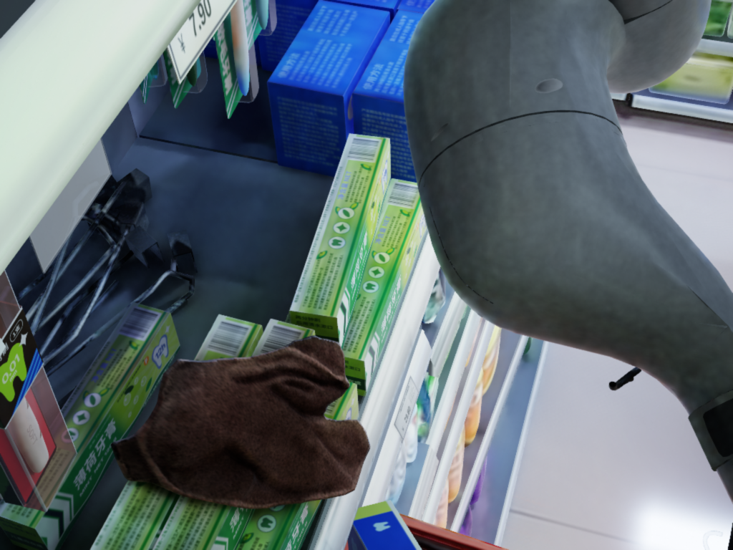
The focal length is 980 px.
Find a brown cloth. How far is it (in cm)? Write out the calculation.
Position in the image: (234, 404)
Opposite edges: (113, 453), (325, 416)
Apparent size = √((325 − 113)² + (453 − 416)²) = 215 px
Real size ≈ 13.6 cm
Depth = focal length × real size ÷ apparent size = 980 × 13.6 ÷ 215 = 62.0 cm
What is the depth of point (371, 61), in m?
0.848
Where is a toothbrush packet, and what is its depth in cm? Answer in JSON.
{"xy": [241, 49], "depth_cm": 67.1}
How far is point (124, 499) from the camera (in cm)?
58.9
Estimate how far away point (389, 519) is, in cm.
79.9
